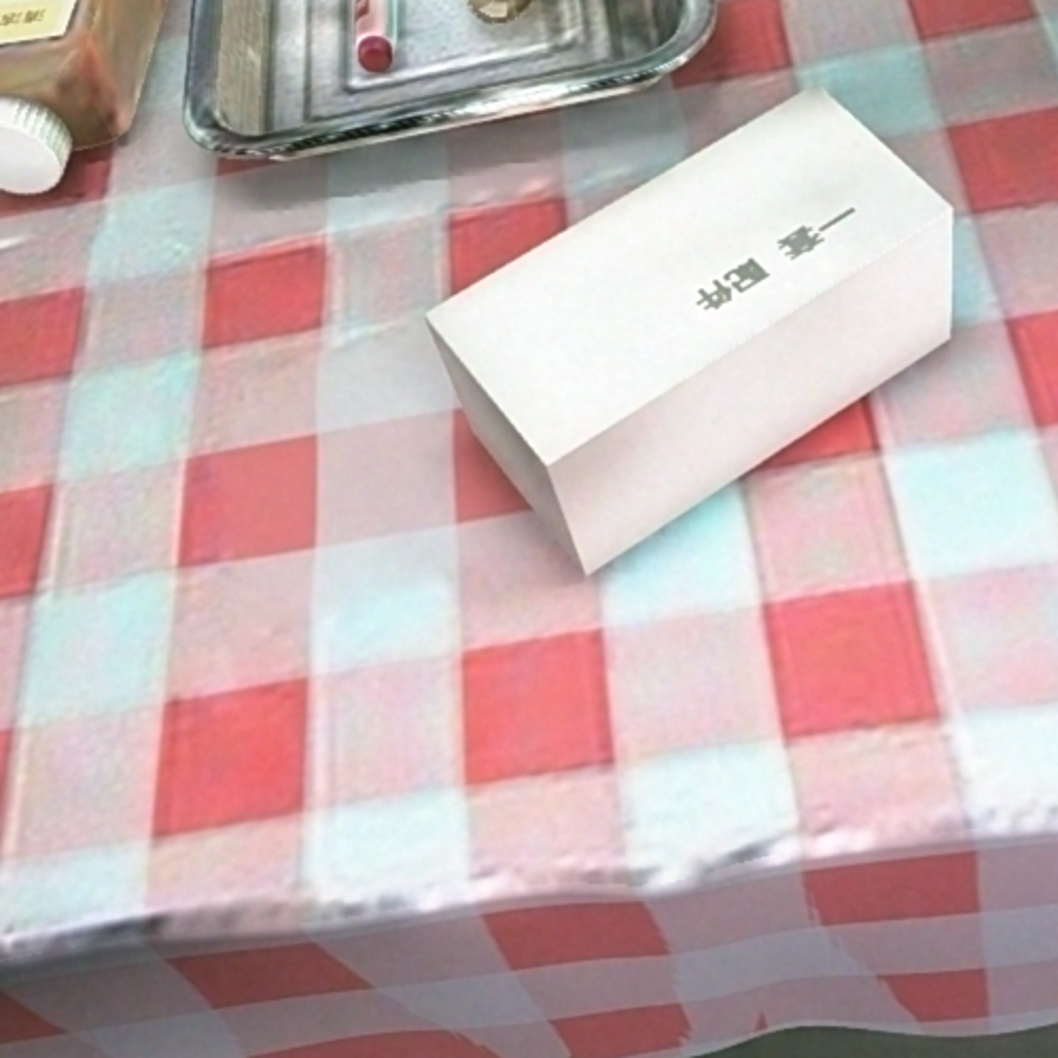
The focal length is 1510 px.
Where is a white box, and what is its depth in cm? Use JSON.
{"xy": [751, 323], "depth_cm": 37.9}
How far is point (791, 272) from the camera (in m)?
0.386
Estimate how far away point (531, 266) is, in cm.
40.2
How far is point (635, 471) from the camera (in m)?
0.388
